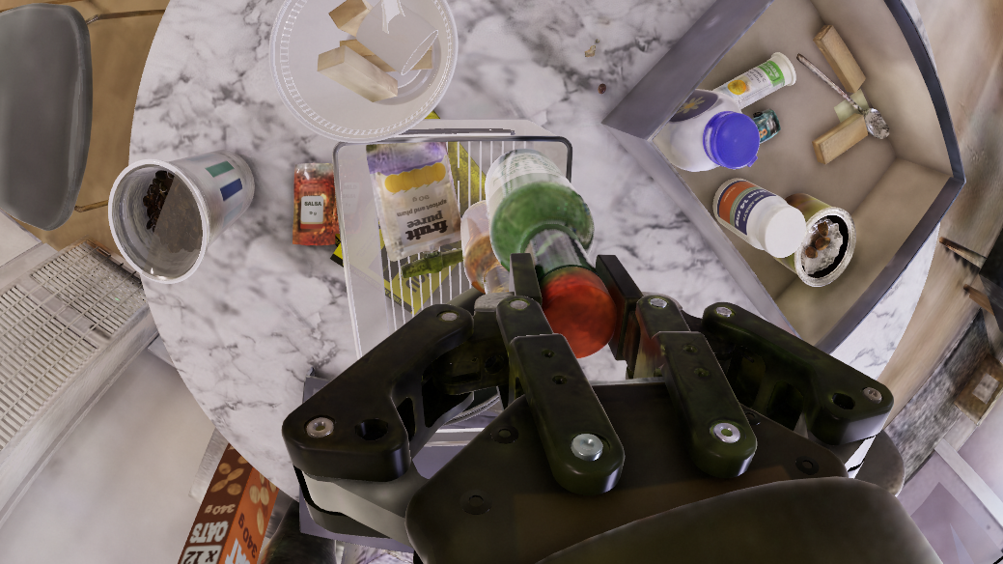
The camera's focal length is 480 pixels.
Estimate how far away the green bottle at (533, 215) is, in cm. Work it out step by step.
Physical span ≈ 4.6 cm
Edge pixels: (488, 220), (589, 210)
Span in pixels = √((589 - 488)² + (220 - 210)²) = 101 px
Distance = focal length · physical span / span in pixels = 480 · 4.6 / 101 = 21.9 cm
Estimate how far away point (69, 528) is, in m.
0.622
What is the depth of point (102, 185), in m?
1.089
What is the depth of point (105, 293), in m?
1.035
